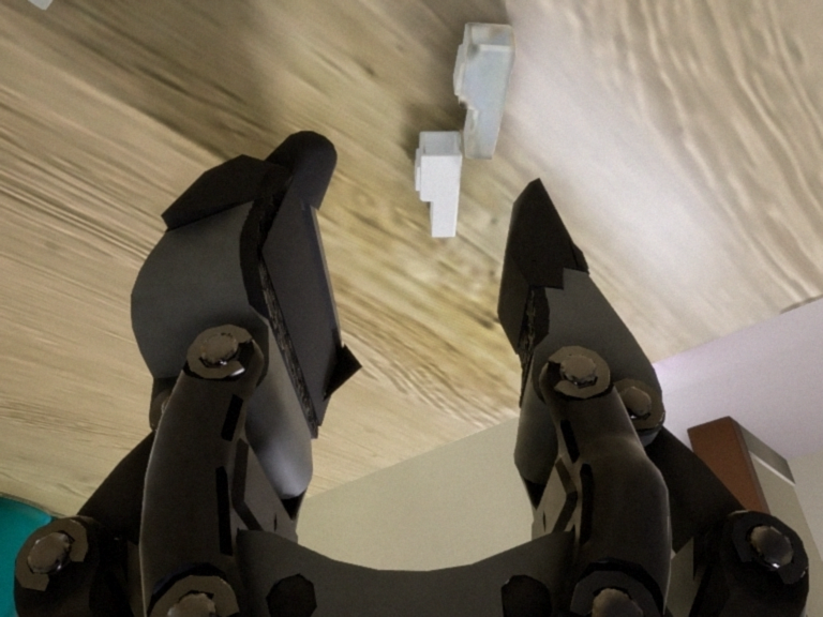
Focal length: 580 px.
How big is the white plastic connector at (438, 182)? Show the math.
Actual span ≈ 2.6 cm
Endpoints: (438, 132), (438, 236)
Span in pixels = 236 - 132 = 104 px
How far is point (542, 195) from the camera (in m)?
0.118
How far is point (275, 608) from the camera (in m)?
0.064
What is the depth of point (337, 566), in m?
0.067
